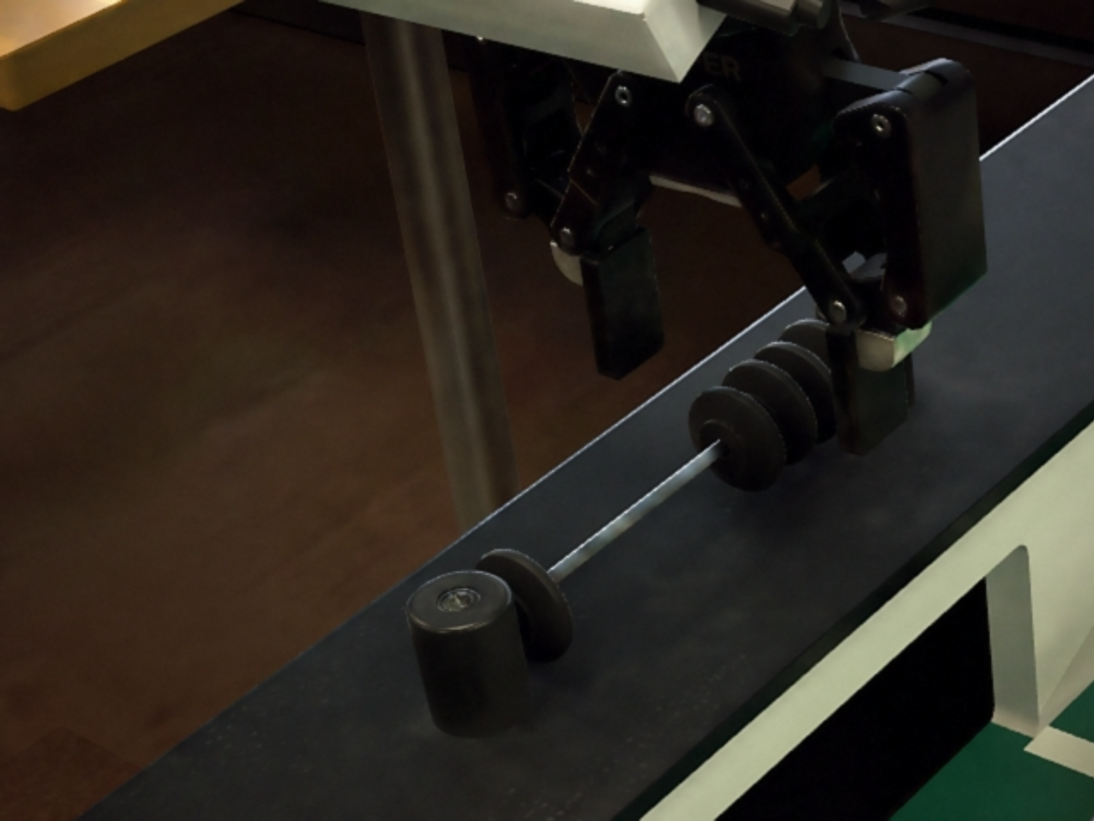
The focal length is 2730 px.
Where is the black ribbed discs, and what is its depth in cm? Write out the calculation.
Location: (735, 414)
Edges: (695, 398), (777, 480)
Apparent size = √((777 - 695)² + (480 - 398)²) = 116 px
True size ≈ 3.1 cm
Depth = focal length · true size / apparent size = 2730 · 3.1 / 116 = 73.0 cm
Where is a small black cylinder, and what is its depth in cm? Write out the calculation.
Location: (482, 661)
Edges: (451, 573), (490, 735)
Apparent size = √((490 - 451)² + (735 - 573)²) = 167 px
True size ≈ 4.1 cm
Depth = focal length · true size / apparent size = 2730 · 4.1 / 167 = 67.0 cm
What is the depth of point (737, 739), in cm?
69.9
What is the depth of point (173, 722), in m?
2.141
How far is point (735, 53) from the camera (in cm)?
64.2
